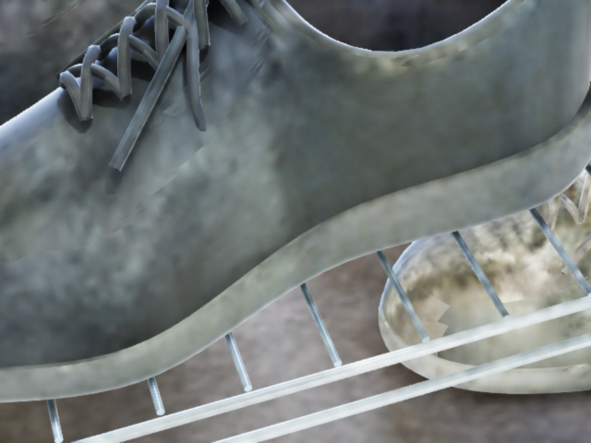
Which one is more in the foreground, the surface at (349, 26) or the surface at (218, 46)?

surface at (218, 46)

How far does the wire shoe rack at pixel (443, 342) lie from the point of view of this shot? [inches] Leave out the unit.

18.2

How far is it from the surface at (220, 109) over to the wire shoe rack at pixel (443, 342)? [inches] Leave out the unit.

4.3

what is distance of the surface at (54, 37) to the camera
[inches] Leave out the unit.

20.8

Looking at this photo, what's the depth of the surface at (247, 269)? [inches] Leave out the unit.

18.3

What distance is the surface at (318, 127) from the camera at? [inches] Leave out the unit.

17.9

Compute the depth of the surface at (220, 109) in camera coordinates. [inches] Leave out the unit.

17.1

